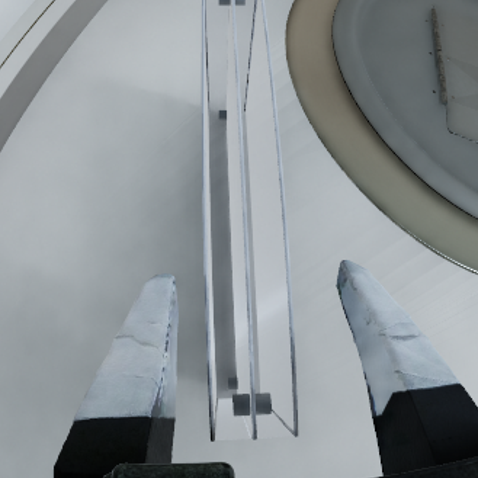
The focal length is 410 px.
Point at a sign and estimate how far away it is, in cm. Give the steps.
Pixel: (230, 114)
Edges: (202, 206), (284, 203)
Size in pixels = √((284 − 202)² + (206 − 203)²) = 82 px
Actual size ≈ 2.2 cm
Distance = focal length × actual size ÷ size in pixels = 410 × 2.2 ÷ 82 = 11.0 cm
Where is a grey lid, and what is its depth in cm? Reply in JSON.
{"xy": [395, 31], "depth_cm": 23.4}
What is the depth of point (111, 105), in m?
0.22
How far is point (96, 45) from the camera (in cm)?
22.7
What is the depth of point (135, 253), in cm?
20.7
